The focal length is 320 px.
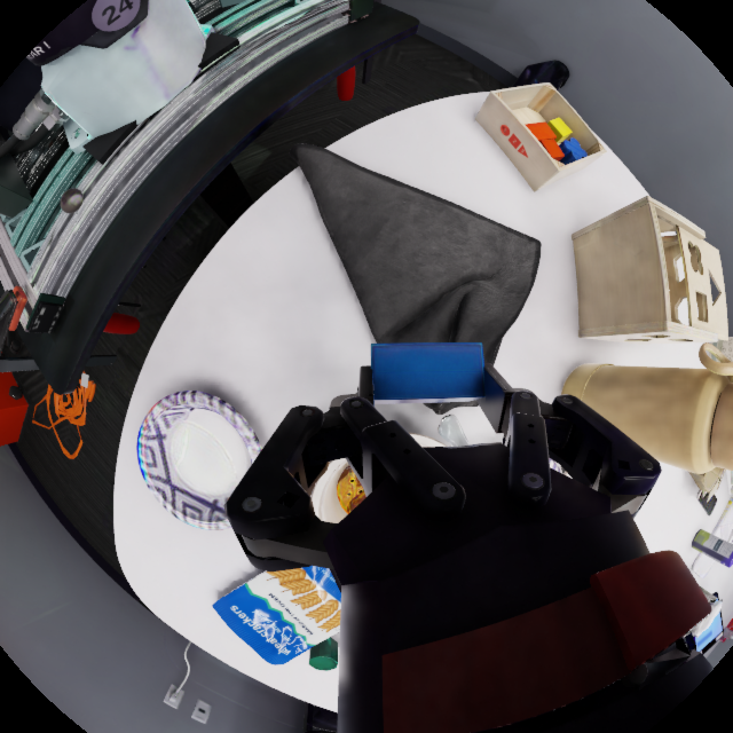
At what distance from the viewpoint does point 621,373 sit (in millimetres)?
251

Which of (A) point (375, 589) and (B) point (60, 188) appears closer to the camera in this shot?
(A) point (375, 589)

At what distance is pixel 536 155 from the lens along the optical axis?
0.28m

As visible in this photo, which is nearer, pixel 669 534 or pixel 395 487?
pixel 395 487

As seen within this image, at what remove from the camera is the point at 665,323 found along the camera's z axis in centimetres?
19.8

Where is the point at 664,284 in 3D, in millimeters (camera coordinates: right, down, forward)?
(279, -77, 196)

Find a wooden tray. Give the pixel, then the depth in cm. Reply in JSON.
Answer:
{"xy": [514, 138], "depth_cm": 29.0}

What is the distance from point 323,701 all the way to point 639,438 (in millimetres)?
633

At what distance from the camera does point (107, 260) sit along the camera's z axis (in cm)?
20.9

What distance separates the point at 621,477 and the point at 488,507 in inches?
1.88

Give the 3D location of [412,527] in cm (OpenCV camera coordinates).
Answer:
(1.1, 3.9, 7.0)

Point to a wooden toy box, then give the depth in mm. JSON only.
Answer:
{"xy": [637, 286], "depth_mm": 232}

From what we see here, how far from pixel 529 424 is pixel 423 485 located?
47 millimetres

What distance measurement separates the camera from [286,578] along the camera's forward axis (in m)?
0.30

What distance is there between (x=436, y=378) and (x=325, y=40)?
37.3cm

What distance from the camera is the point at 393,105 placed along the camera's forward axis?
1.04 meters

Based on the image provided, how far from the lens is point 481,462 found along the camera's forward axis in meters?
0.09

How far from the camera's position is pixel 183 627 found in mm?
313

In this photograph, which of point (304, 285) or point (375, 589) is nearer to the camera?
point (375, 589)

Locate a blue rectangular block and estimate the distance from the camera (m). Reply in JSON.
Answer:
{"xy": [463, 380], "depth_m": 0.155}

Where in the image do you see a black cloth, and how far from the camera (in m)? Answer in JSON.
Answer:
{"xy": [428, 267], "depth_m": 0.315}
